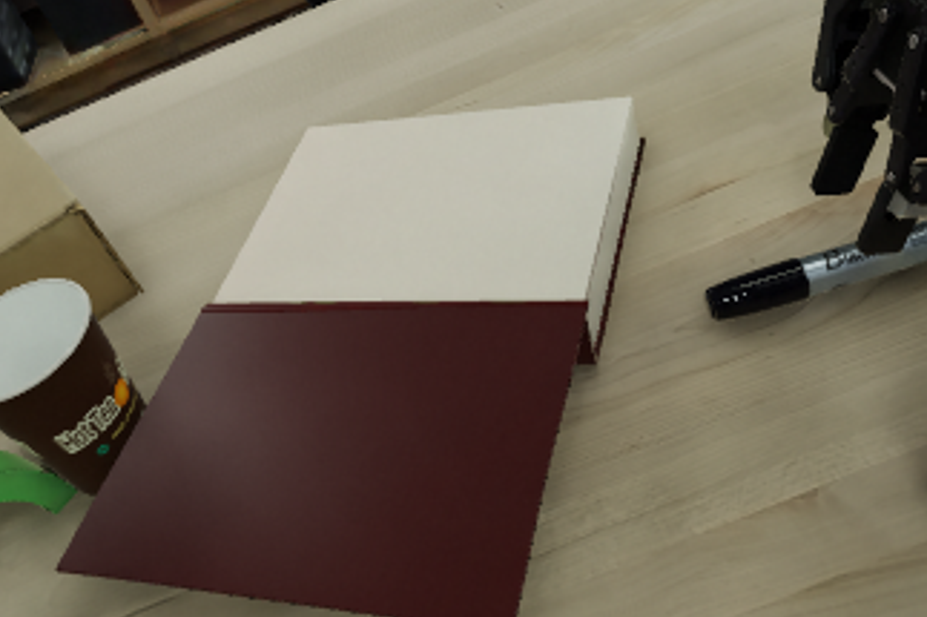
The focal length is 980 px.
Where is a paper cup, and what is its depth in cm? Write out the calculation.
Position in the image: (1, 365)
Opposite edges: (9, 438), (94, 318)
Size in pixels = sqrt((94 - 9)^2 + (438 - 318)^2) = 147 px
Real size: about 8.0 cm
Depth = focal length * real size / size in pixels = 980 * 8.0 / 147 = 53.3 cm
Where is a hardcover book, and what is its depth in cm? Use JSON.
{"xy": [423, 434], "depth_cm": 48.4}
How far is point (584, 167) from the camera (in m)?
0.59
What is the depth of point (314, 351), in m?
0.55
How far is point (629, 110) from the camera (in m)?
0.62
